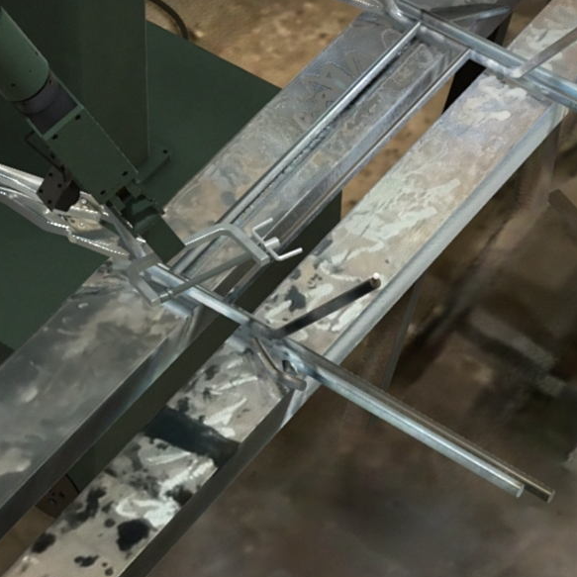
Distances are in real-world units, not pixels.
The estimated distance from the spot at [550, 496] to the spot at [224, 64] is 1.3 metres.
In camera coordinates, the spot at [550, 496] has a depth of 2.1 metres.
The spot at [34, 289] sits 3.0 metres from the camera.
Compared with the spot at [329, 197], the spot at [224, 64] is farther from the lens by 1.0 metres.
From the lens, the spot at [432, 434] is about 2.1 metres away.
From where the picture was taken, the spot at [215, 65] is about 3.2 metres away.
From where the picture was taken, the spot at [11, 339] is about 2.9 metres away.
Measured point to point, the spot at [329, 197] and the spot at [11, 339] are 0.8 metres apart.
